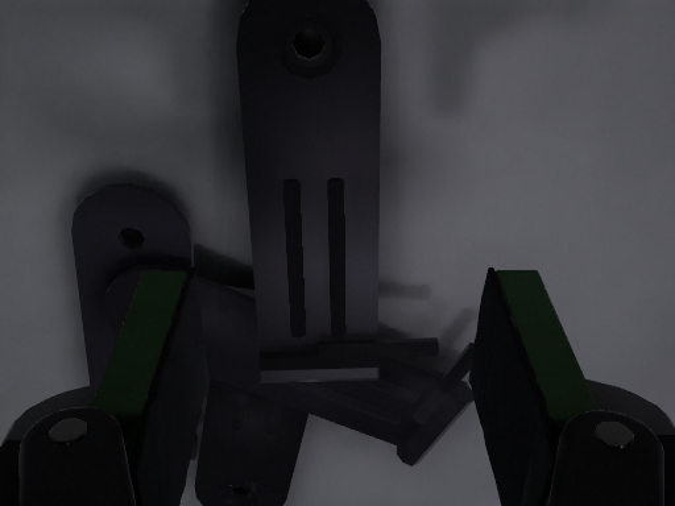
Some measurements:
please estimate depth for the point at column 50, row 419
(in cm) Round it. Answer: Maybe 10cm.
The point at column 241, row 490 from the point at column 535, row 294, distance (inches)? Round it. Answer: It comes to 7in.
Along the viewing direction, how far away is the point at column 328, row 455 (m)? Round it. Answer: It's roughly 0.25m from the lens.
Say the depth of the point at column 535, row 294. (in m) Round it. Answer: 0.13m.
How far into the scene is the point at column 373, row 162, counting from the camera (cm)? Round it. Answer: I'd say 18cm.
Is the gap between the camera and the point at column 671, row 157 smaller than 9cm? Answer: no
